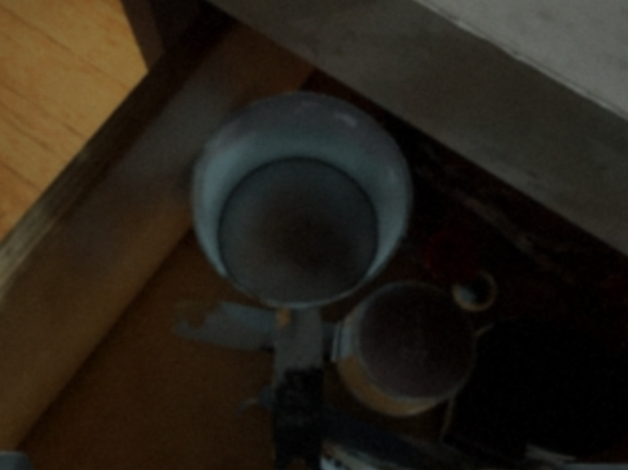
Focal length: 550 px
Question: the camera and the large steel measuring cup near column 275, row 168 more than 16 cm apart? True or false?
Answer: true

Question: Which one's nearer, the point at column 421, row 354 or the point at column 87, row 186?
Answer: I'd say the point at column 87, row 186.

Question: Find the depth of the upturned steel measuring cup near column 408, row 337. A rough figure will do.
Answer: It's about 20 cm away.

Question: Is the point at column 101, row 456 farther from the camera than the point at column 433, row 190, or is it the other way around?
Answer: The point at column 433, row 190 is further.

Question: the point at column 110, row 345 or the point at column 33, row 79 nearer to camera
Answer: The point at column 110, row 345, I think.

